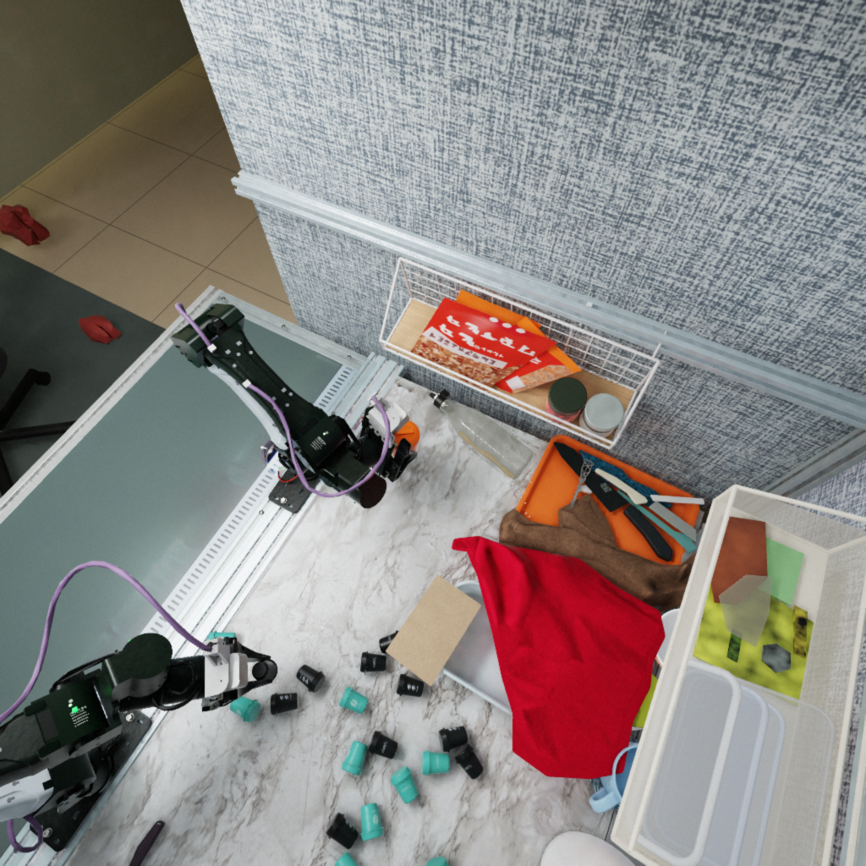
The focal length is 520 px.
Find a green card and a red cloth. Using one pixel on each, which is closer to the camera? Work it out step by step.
Green card: at (783, 574), depth ≈ 64.0 cm
Red cloth: at (601, 679), depth ≈ 82.4 cm
Comparison: 64.0 < 82.4
Closer: green card
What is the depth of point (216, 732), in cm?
86.3
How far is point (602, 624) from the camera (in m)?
0.863
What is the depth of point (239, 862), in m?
0.784
